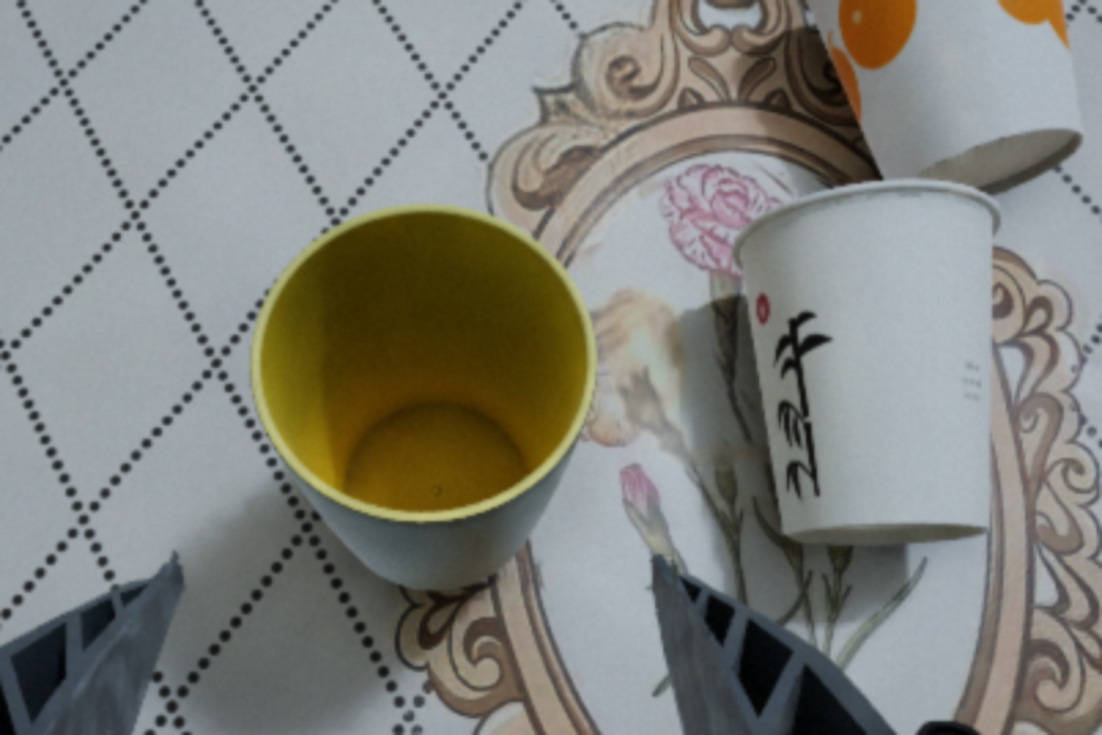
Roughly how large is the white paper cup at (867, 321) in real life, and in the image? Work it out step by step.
Real size ≈ 10.8 cm
Edge pixels: (867, 184), (867, 545)
Size in the image = 545 - 184 = 361 px
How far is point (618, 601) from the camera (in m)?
0.29
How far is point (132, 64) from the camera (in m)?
0.35
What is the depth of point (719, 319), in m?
0.32
